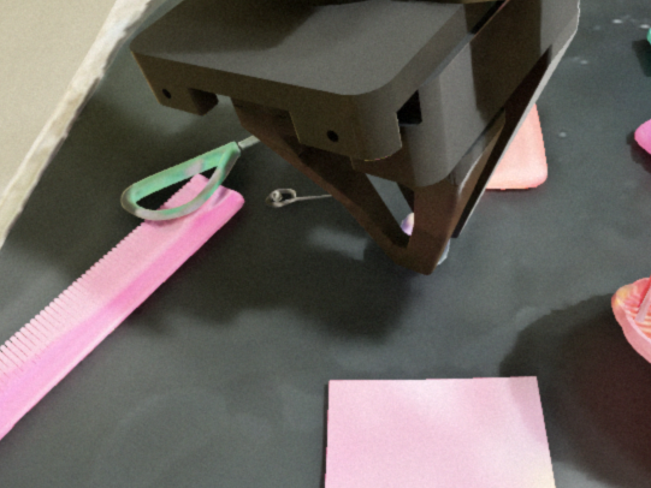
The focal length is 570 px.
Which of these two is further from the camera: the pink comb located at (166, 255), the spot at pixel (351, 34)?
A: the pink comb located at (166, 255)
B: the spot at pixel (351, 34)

A: the pink comb located at (166, 255)

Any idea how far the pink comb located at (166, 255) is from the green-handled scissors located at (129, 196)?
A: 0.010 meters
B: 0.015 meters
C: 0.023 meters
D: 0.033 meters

D: 0.033 meters

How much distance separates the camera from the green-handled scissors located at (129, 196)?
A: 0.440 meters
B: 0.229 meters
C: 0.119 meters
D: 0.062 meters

B: 0.229 meters

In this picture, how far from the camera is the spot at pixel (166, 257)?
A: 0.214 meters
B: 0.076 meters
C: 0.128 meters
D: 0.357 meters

A: 0.214 meters

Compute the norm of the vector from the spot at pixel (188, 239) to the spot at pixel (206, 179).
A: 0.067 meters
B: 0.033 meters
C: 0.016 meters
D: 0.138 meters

B: 0.033 meters

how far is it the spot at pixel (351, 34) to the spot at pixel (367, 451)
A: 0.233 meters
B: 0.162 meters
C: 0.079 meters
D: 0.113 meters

D: 0.113 meters

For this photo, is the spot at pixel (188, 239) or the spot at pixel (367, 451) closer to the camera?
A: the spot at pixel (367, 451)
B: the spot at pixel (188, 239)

A: the spot at pixel (367, 451)

